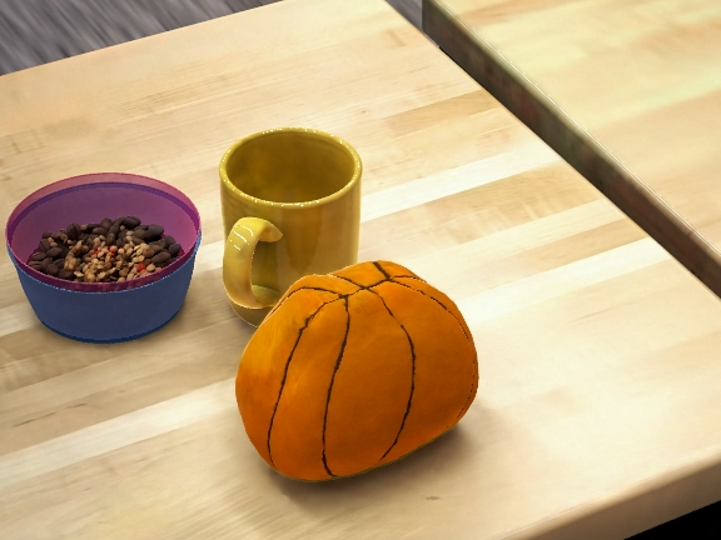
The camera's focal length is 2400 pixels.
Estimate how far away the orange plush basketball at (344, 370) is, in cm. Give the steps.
True size ≈ 14.0 cm
Edge pixels: (234, 398), (474, 338)
Size in the image = sqrt((474 - 234)^2 + (398 - 338)^2) = 247 px
Depth = focal length * true size / size in the image = 2400 * 14.0 / 247 = 136.0 cm
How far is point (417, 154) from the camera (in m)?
1.664
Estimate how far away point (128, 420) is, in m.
1.423
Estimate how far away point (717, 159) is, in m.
1.669
